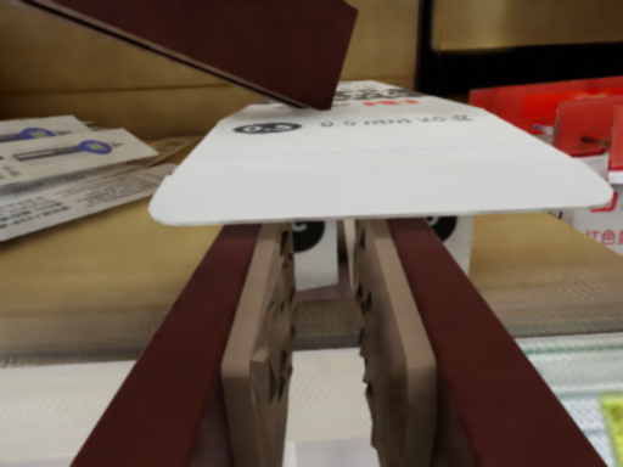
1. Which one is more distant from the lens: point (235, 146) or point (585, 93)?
point (585, 93)
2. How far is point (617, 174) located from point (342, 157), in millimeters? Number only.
199
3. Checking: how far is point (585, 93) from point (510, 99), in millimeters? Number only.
49
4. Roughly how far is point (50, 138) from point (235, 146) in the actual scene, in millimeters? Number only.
216
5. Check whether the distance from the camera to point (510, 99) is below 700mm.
Yes
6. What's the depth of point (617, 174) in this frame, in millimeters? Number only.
198
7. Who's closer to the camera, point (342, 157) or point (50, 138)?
point (342, 157)
